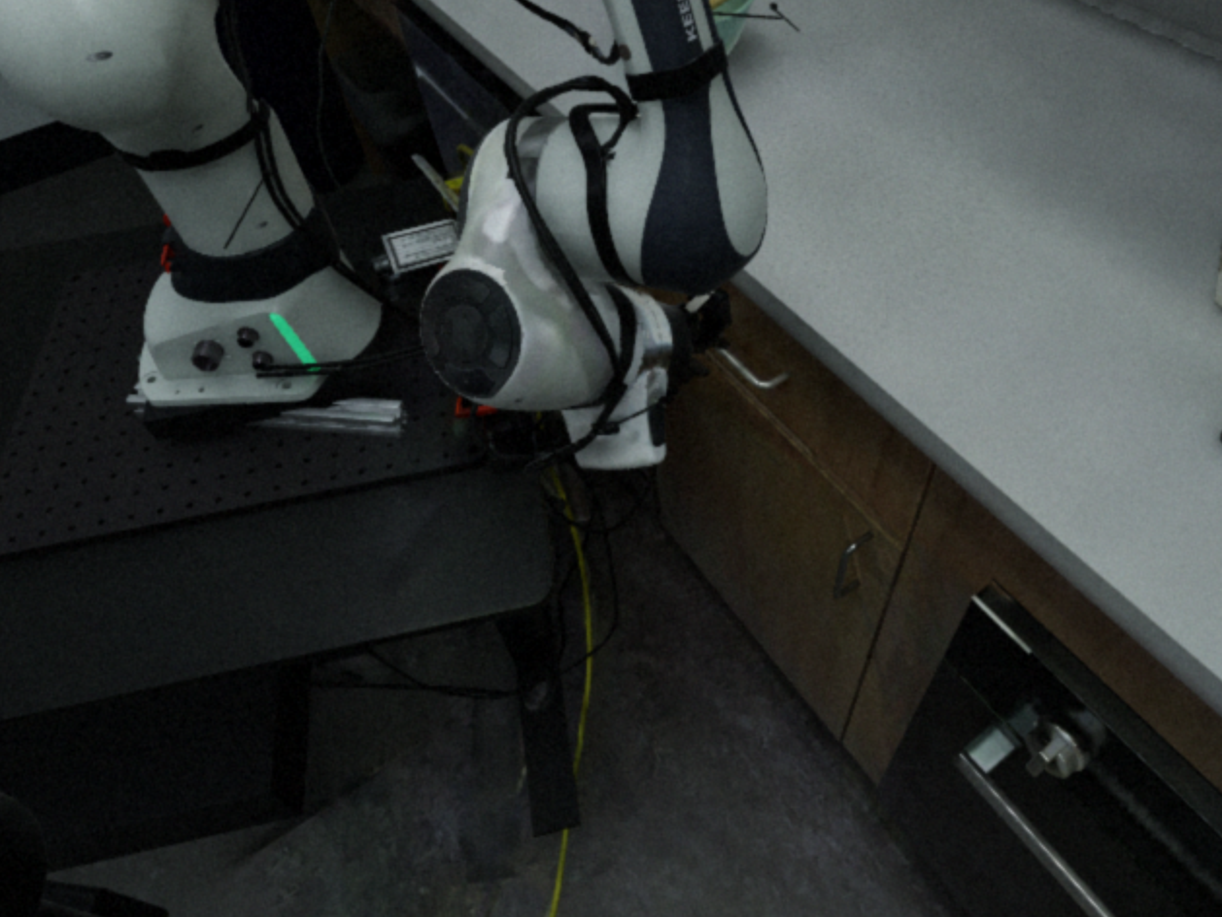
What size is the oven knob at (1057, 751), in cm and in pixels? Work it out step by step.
True span ≈ 4.6 cm
Edges: (1057, 716), (1057, 777)
Span in pixels = 777 - 716 = 61 px
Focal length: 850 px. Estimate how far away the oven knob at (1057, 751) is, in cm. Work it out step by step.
Depth = focal length * true span / span in pixels = 850 * 4.6 / 61 = 64.1 cm
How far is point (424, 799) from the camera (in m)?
1.322
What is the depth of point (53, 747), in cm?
128.5
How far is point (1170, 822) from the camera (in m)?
0.607
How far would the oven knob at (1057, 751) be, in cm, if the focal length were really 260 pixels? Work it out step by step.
Depth = focal length * true span / span in pixels = 260 * 4.6 / 61 = 19.6 cm
